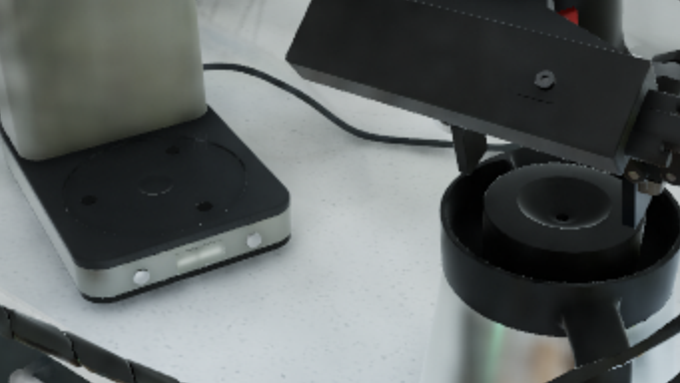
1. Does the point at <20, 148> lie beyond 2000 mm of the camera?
no
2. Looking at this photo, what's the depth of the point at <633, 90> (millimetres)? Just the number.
384
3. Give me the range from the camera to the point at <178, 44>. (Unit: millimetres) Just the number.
945
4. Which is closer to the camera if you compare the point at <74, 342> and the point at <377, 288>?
point at <74, 342>
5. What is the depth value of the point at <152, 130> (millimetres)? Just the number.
973
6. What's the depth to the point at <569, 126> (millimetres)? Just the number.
389
